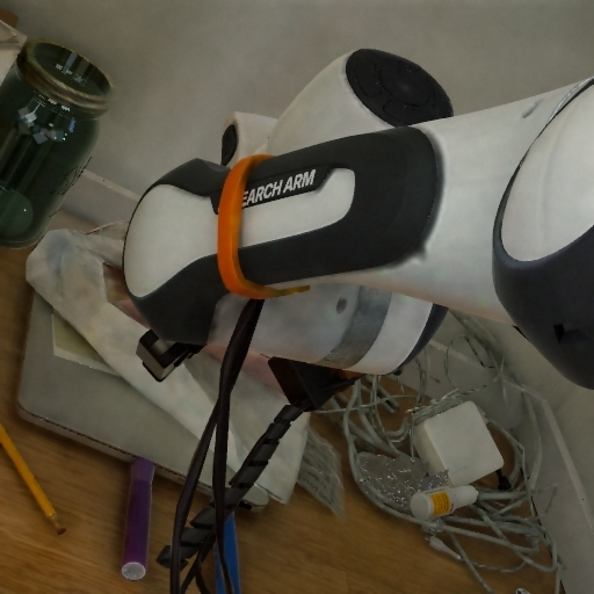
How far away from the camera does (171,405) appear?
111.0 centimetres

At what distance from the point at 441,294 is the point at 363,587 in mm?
576

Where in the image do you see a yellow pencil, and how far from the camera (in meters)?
(9, 446), 0.985 meters

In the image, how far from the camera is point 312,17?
1.214 metres

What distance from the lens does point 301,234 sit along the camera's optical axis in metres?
0.610

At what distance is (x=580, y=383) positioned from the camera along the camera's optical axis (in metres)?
0.384

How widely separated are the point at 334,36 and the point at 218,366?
319mm

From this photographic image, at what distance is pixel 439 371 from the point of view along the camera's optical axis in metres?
1.421

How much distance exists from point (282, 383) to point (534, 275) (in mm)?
509

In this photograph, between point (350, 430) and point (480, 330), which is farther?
point (480, 330)

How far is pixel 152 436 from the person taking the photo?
1072mm

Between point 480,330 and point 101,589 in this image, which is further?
point 480,330

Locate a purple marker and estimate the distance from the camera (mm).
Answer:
[140,502], 1000 mm

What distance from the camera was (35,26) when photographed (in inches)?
47.20

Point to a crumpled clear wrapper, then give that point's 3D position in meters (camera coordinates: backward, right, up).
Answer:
[378,468], at (-1.222, 0.073, -0.153)

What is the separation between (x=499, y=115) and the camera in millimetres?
566

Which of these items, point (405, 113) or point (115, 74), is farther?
point (115, 74)

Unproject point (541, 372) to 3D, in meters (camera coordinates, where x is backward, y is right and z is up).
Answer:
(-1.447, 0.259, -0.081)

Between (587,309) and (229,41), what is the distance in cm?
90.7

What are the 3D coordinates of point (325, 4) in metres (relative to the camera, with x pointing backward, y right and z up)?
(-1.208, 0.025, 0.260)
